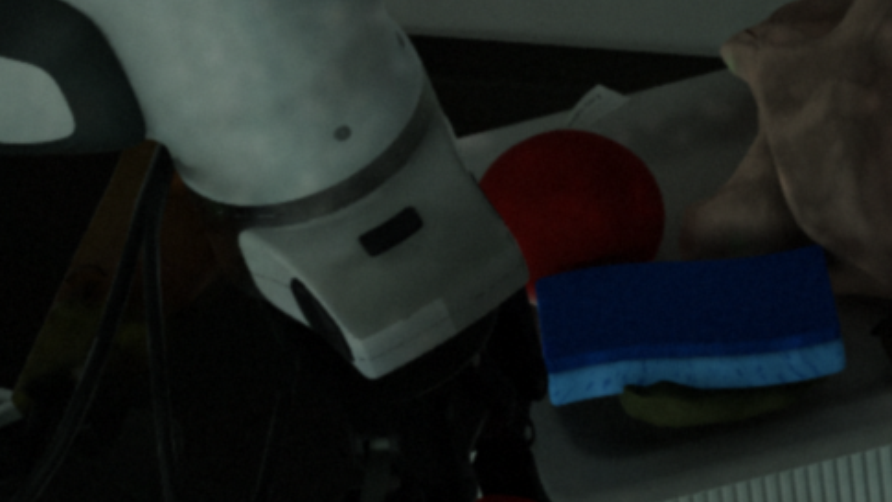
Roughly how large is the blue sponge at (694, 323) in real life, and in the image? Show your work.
Actual size: about 10.9 cm
Opposite edges: (542, 339), (836, 310)
Apparent size = sqrt((836 - 542)^2 + (339 - 310)^2) = 295 px
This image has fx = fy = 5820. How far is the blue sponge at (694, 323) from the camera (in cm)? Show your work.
Depth = focal length * actual size / apparent size = 5820 * 10.9 / 295 = 215.0 cm
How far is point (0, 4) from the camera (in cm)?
187.0
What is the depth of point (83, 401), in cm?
181.7
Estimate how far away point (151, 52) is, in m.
1.854
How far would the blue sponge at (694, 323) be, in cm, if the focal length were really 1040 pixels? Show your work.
Depth = focal length * actual size / apparent size = 1040 * 10.9 / 295 = 38.4 cm
